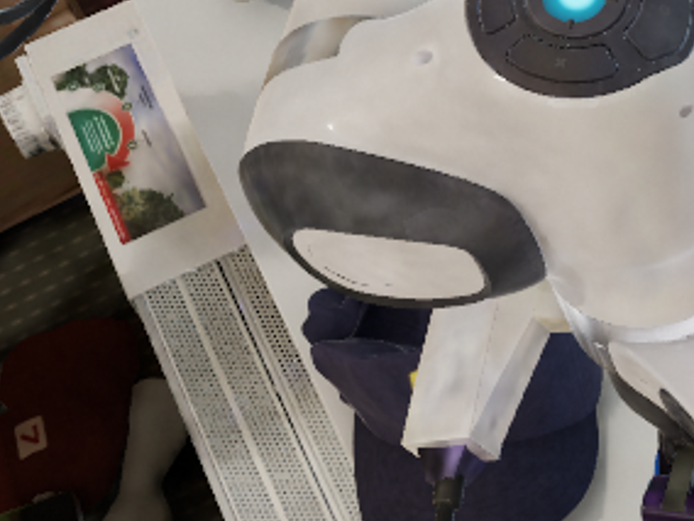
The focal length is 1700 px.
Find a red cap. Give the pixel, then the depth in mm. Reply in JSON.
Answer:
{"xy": [81, 439], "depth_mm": 1998}

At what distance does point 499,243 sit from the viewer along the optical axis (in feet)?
1.836

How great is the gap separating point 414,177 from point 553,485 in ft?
1.634

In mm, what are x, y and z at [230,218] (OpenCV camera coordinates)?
(-95, -34, 1422)

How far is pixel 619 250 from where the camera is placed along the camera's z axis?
55.5 centimetres

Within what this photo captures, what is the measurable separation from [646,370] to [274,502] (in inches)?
27.70

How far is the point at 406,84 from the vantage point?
1.790 feet

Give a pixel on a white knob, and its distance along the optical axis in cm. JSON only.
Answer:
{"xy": [23, 106], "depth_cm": 155.5}

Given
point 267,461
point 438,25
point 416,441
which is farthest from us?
point 267,461

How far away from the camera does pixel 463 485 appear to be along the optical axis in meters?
0.651

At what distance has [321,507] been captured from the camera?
49.76 inches

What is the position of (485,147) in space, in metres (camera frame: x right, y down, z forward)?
(0.044, -0.035, 0.537)

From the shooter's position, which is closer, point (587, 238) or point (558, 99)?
point (558, 99)

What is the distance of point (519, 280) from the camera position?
0.579 m

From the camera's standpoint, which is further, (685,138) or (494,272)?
(494,272)

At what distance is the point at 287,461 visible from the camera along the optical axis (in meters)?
1.291

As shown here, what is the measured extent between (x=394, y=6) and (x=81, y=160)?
0.937 meters

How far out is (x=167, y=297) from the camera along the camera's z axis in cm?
139.6

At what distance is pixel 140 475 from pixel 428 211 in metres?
1.485
